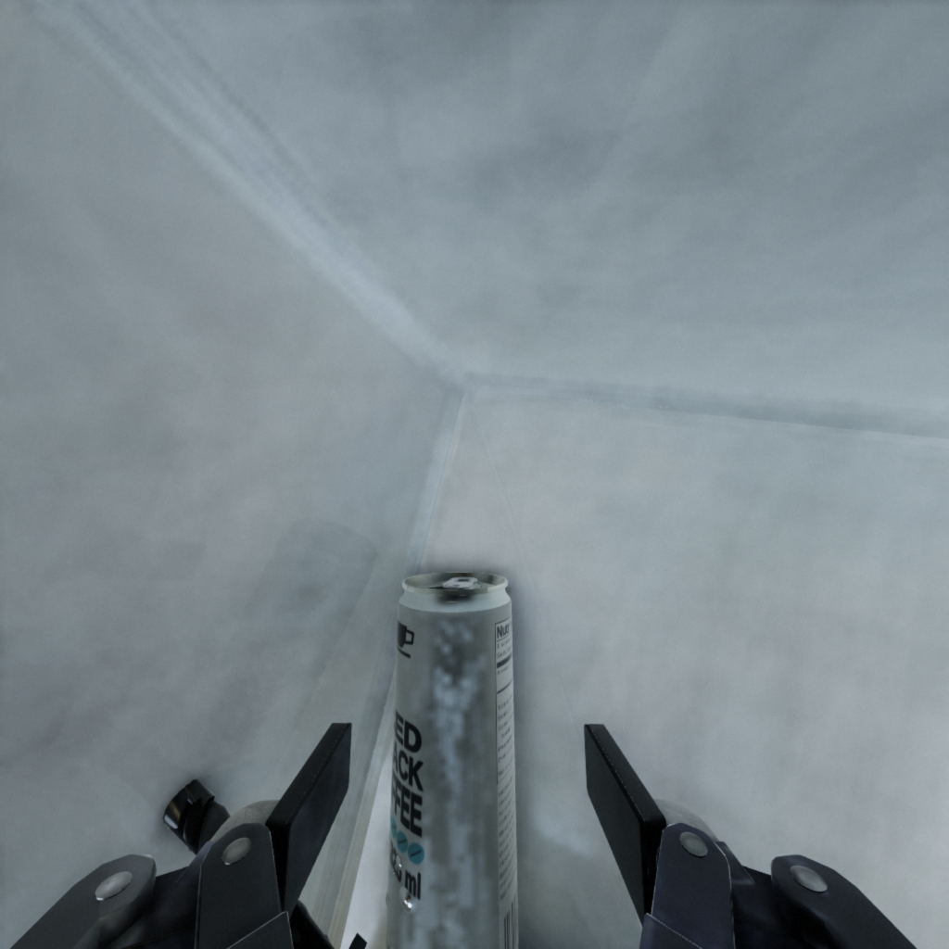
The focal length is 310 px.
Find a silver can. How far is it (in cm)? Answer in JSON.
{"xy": [434, 853], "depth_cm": 12.0}
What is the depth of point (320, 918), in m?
0.177
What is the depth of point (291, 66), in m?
0.061
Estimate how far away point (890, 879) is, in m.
0.121
